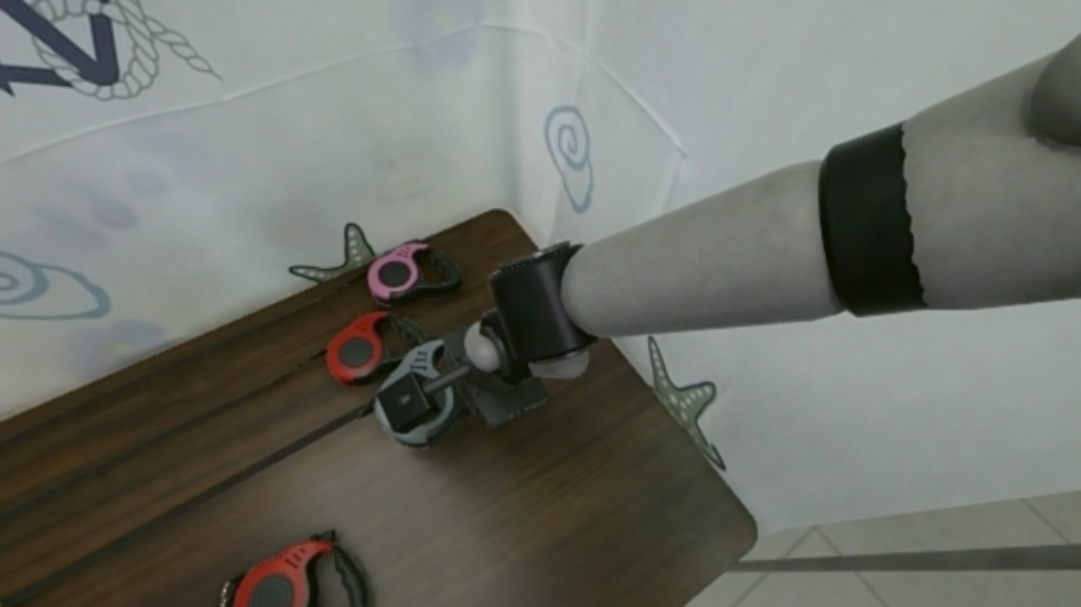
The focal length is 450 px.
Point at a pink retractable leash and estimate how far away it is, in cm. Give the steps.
Pixel: (397, 284)
Endpoints: (368, 284), (454, 262)
Apparent span = √((454 − 368)² + (284 − 262)²) = 89 px
True span ≈ 12.3 cm
Distance = focal length × true span / apparent span = 450 × 12.3 / 89 = 62.2 cm
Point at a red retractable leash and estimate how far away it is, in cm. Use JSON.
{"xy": [290, 598], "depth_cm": 45.2}
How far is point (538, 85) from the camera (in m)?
0.540
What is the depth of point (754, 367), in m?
0.439
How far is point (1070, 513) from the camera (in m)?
1.347
